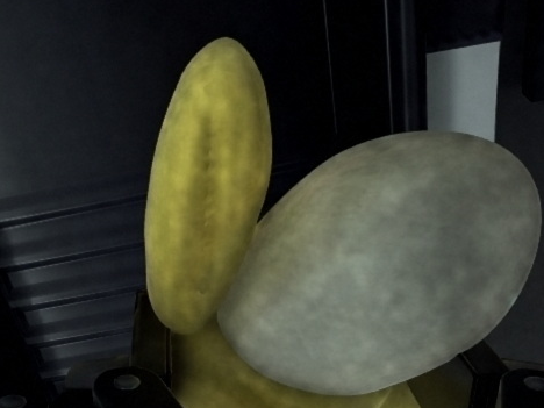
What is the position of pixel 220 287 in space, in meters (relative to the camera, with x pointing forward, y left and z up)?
(0.148, 0.010, -0.016)

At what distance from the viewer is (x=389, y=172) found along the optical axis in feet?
0.441

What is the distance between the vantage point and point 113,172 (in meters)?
0.233

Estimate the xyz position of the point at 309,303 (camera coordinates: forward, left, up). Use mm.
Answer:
(138, -7, -18)

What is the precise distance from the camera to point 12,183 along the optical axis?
23.0 cm

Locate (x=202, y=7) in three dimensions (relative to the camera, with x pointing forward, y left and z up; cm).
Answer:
(21.2, 1.9, 5.3)

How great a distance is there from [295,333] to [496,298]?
35mm

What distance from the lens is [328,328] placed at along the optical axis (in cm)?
13.9

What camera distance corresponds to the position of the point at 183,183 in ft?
0.448

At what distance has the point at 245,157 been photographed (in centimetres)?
13.6

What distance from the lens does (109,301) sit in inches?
10.20

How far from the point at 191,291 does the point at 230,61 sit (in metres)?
0.042

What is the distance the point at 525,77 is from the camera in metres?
1.085

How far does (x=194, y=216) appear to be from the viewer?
139 millimetres
